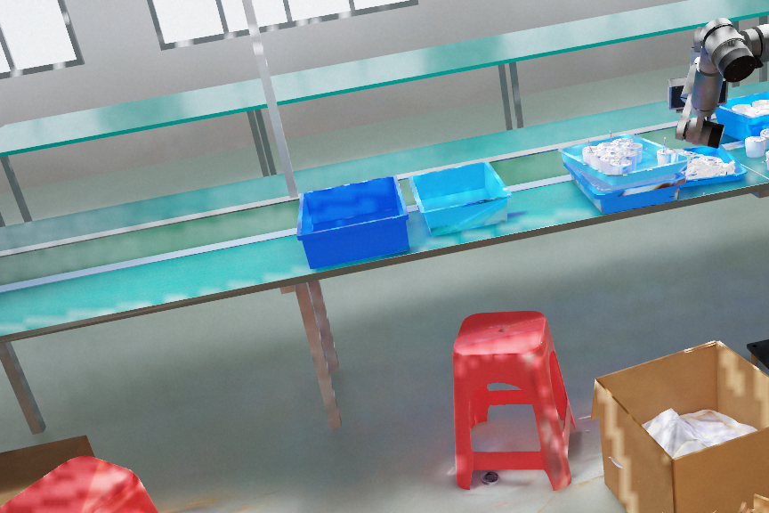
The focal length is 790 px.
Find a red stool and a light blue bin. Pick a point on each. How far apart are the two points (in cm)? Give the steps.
Red stool: at (528, 346), depth ≈ 221.7 cm
Light blue bin: at (486, 203), depth ≈ 226.6 cm
Difference across the image ≈ 42.0 cm
Depth difference = 226.6 − 221.7 = 4.9 cm
Straight-line distance = √(difference across the image² + depth difference²) = √(42.0² + 4.9²) = 42.3 cm
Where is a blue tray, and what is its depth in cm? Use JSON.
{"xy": [613, 203], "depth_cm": 222.6}
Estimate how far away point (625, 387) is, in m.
2.194
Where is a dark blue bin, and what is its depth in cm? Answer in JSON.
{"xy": [371, 212], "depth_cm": 255.3}
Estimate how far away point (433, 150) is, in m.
3.184
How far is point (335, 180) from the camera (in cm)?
300.3
